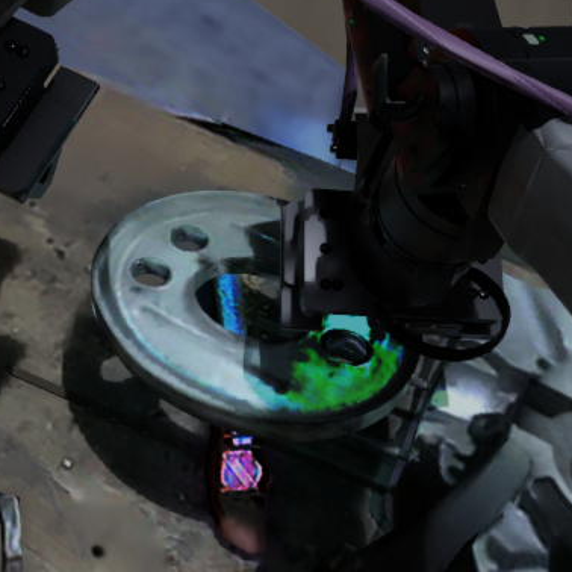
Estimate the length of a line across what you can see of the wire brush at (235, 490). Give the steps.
True span ≈ 3.8 cm
Endpoints: (206, 488), (267, 493)
Span in pixels = √((267 − 206)² + (493 − 488)²) = 61 px
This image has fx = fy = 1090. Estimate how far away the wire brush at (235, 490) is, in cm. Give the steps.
Depth = focal length × true span / span in pixels = 1090 × 3.8 / 61 = 67.9 cm
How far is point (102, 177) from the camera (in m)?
0.822
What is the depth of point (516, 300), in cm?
69.1
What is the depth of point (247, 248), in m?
0.648
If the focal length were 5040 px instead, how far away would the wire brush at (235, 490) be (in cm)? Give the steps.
Depth = focal length × true span / span in pixels = 5040 × 3.8 / 61 = 314.0 cm
